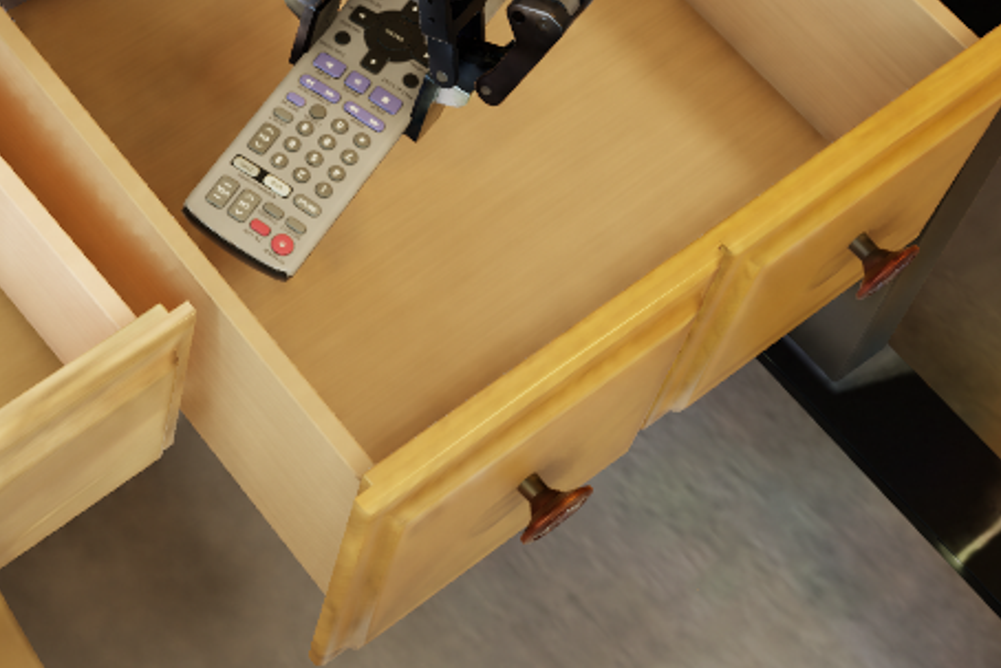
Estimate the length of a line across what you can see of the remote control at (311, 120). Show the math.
Physical size ≈ 5.2 cm
Edge pixels: (273, 90), (374, 169)
Apparent size = sqrt((374 - 273)^2 + (169 - 90)^2) = 128 px
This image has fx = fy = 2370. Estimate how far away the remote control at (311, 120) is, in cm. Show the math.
Distance = focal length * physical size / apparent size = 2370 * 5.2 / 128 = 96.3 cm
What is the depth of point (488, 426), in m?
0.85
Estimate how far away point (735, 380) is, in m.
1.66
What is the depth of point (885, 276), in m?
0.96
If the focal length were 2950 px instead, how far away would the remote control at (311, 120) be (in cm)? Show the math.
Distance = focal length * physical size / apparent size = 2950 * 5.2 / 128 = 119.8 cm
